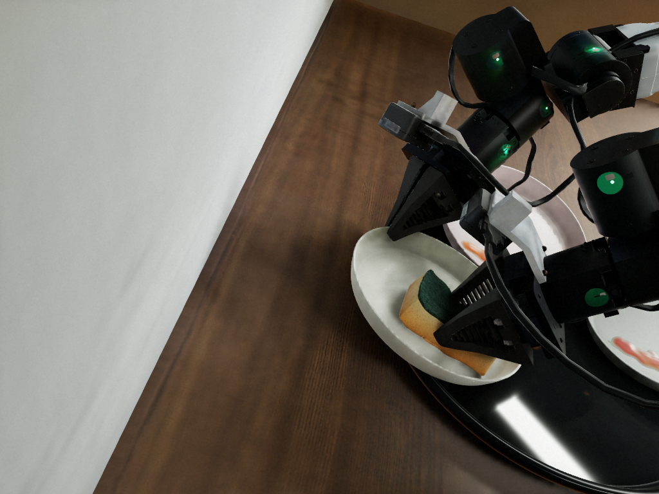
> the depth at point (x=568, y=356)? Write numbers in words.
Sixty-two centimetres
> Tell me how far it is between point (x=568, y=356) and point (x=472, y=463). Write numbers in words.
Nineteen centimetres
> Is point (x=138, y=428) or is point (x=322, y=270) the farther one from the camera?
Point (x=322, y=270)
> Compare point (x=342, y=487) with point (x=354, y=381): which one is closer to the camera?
Point (x=342, y=487)
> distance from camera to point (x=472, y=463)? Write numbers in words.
Fifty centimetres
